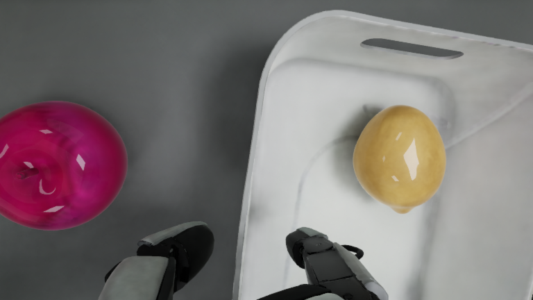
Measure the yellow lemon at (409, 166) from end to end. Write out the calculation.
True span ≈ 7.0 cm
Opposite edges: (367, 124), (435, 192)
Span in the image = √((435 − 367)² + (192 − 124)²) = 96 px
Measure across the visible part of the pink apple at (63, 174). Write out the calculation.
True span ≈ 7.5 cm
Opposite edges: (63, 101), (63, 228)
Span in the image = 228 − 101 = 127 px
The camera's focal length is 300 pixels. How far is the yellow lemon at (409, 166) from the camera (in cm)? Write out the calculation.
Distance from the camera = focal length × true span ÷ span in the image = 300 × 7.0 ÷ 96 = 21.9 cm
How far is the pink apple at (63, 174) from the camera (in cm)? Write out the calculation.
Distance from the camera = focal length × true span ÷ span in the image = 300 × 7.5 ÷ 127 = 17.7 cm
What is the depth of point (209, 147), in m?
0.246
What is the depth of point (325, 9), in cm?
24.4
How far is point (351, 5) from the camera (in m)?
0.247
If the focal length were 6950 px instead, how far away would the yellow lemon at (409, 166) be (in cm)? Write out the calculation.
Distance from the camera = focal length × true span ÷ span in the image = 6950 × 7.0 ÷ 96 = 506.8 cm
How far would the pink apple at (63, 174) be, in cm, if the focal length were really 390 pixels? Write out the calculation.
Distance from the camera = focal length × true span ÷ span in the image = 390 × 7.5 ÷ 127 = 23.0 cm
